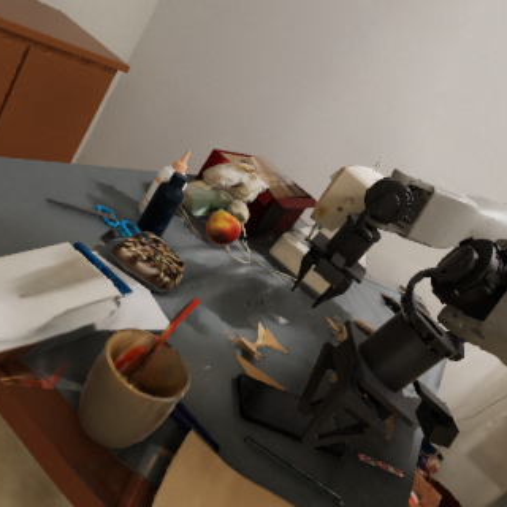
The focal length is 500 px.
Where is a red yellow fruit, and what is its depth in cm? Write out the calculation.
Location: (224, 224)
Endpoints: (205, 228), (240, 228)
Size in pixels = 240 - 205 = 35 px
True size ~ 6.9 cm
Depth = focal length * true size / size in pixels = 500 * 6.9 / 35 = 98.6 cm
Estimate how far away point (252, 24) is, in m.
2.317
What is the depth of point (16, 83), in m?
1.676
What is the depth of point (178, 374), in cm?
49.6
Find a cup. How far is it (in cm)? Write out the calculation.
Location: (135, 411)
Endpoints: (91, 369), (170, 413)
Size in pixels = sqrt((170 - 91)**2 + (413 - 369)**2) = 90 px
True size ~ 8.4 cm
Depth = focal length * true size / size in pixels = 500 * 8.4 / 90 = 46.7 cm
